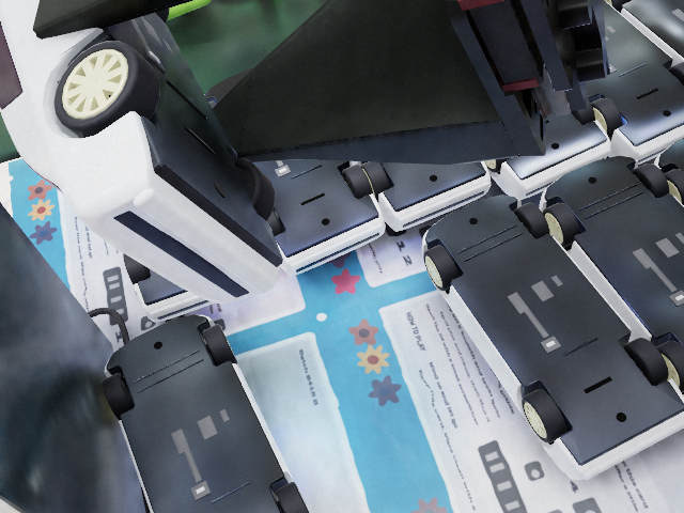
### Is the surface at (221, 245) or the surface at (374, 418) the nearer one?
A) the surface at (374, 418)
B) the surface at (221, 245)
B

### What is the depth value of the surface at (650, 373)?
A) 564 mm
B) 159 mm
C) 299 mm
C

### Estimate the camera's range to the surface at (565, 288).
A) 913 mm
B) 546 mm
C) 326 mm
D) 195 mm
C

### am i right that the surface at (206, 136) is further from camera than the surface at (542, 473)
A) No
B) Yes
A

